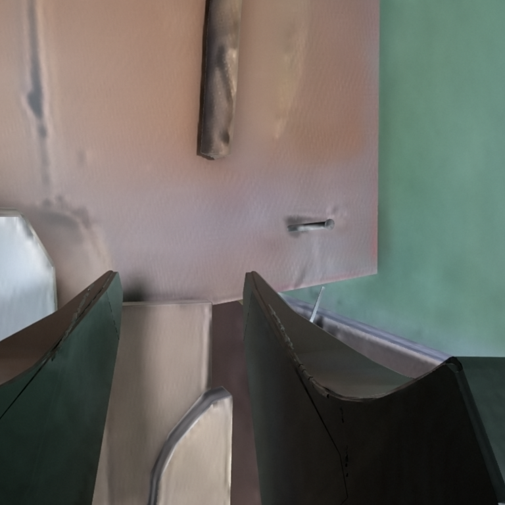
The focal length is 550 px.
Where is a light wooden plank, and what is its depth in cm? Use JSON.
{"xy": [191, 470], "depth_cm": 25.4}
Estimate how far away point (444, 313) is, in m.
0.264
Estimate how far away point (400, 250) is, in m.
0.285
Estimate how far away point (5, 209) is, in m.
0.214
